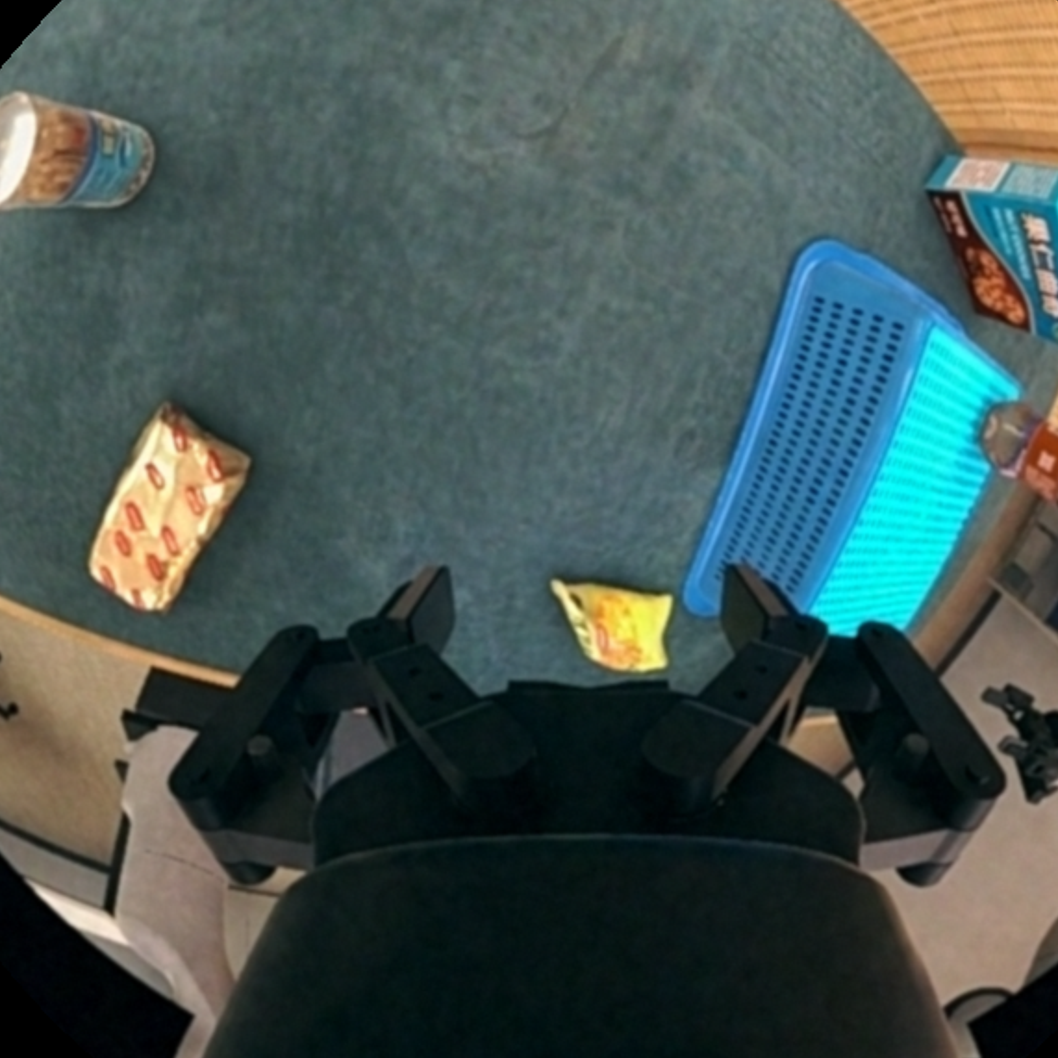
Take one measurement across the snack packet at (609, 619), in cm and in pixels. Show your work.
True span ≈ 6.2 cm
Edges: (605, 664), (613, 587)
Span in the image = √((613 − 605)² + (664 − 587)²) = 77 px
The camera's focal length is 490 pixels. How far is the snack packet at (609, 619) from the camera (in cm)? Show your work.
Distance = focal length × true span / span in the image = 490 × 6.2 / 77 = 39.5 cm
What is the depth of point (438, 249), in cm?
24.8
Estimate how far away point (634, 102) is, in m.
0.223
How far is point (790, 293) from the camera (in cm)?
30.5
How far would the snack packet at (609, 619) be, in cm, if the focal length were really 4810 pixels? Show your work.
Distance = focal length × true span / span in the image = 4810 × 6.2 / 77 = 387.3 cm
